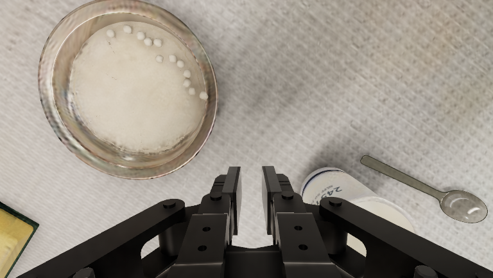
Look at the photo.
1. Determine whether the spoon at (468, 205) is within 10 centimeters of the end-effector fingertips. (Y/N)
N
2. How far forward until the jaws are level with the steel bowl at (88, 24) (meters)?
0.065 meters
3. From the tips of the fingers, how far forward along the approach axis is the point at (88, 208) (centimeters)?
10.0 centimeters
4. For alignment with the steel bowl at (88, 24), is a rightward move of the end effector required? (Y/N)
N
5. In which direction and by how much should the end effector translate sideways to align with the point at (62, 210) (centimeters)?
19.1 centimeters to the left
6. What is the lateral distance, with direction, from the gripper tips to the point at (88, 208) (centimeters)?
16.4 centimeters to the left
